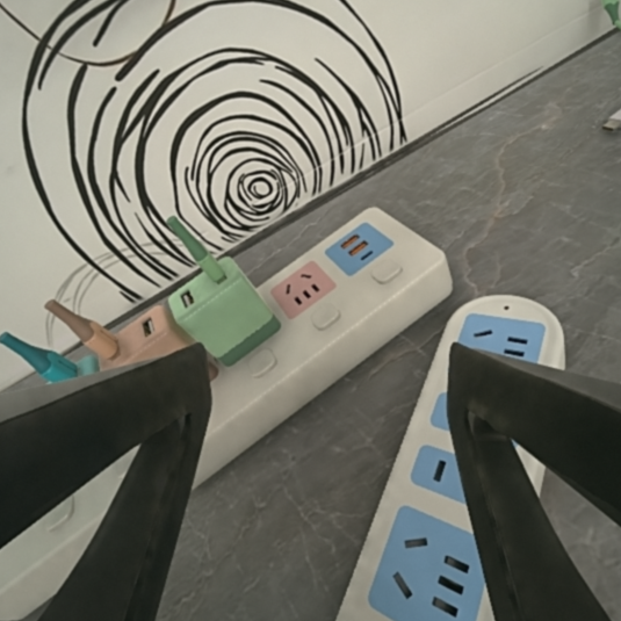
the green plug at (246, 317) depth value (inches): 8.6
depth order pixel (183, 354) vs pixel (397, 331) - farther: pixel (397, 331)
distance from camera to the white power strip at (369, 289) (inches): 8.9
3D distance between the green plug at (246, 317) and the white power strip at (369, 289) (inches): 2.7
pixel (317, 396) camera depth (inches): 9.2
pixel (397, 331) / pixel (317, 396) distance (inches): 2.3
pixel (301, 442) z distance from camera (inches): 8.7
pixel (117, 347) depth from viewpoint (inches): 8.1
